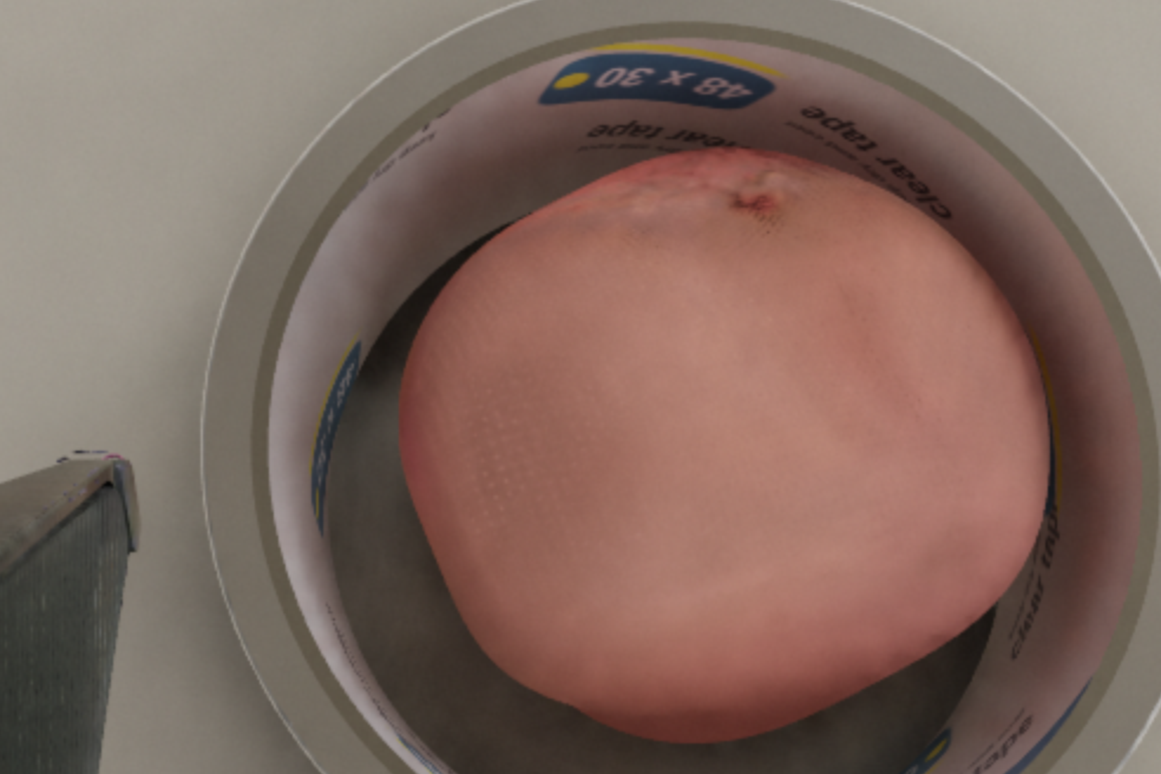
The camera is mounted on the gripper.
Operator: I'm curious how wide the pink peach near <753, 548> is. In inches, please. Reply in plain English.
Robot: The width of the pink peach near <753, 548> is 2 inches.
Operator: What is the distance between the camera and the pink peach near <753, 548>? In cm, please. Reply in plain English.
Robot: The pink peach near <753, 548> sits 16 centimeters from the camera.
